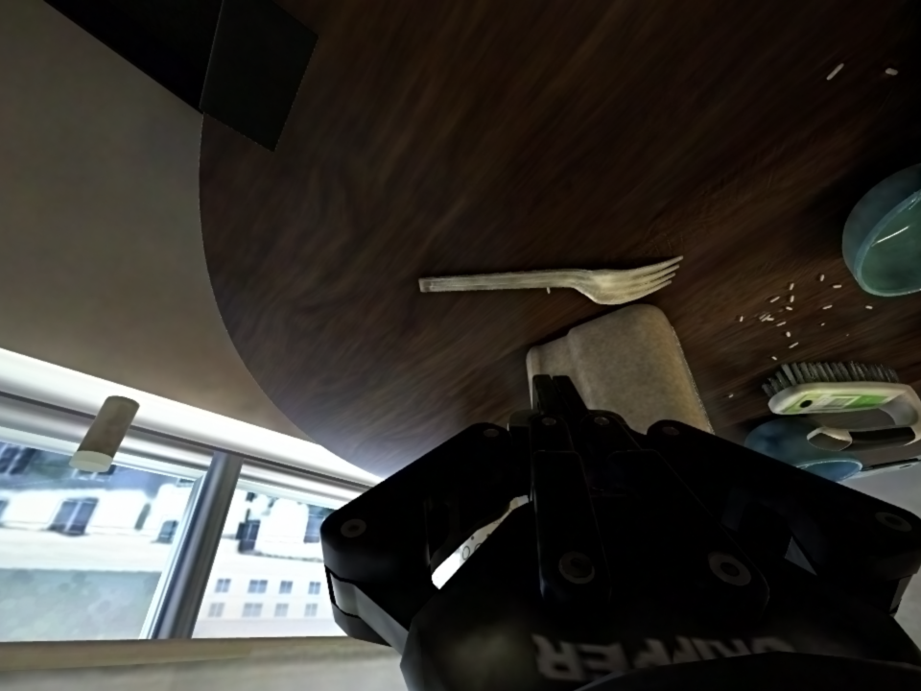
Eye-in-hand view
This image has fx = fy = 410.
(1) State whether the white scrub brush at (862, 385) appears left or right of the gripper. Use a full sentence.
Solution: Aligning the TCP with the white scrub brush at (862, 385) requires a shift to the right.
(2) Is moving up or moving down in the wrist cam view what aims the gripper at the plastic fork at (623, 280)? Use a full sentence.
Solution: For pointing at the plastic fork, the required shift in the wrist image is up.
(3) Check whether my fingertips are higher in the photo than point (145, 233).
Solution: No.
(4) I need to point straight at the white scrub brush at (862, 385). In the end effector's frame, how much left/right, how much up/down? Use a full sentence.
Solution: In the gripper frame, pointing the fingers straight at the white scrub brush at (862, 385) calls for a shift of 0.261 metres right and 0.052 metres down.
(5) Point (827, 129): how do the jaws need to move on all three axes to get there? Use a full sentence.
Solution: Seen from the gripper's frame, the fingertips reach point (827, 129) by moving 0.120 metres right, 0.104 metres up and 0.048 metres forward.
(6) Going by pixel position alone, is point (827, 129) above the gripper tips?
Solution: Yes.
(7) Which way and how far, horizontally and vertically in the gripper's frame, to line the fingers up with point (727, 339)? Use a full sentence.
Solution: To line the gripper up with point (727, 339) in its own frame, it should move 0.151 metres right and 0.016 metres down.
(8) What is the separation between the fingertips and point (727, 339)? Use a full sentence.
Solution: The straight-line distance between the gripper tips and point (727, 339) is 0.200 metres.
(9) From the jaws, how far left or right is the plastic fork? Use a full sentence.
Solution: To be in line with the plastic fork, the fingertips should slide 0.050 metres right.
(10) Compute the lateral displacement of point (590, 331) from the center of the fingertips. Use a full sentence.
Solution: Lining my fingers up with point (590, 331) takes a sideways move of 0.042 metres right.
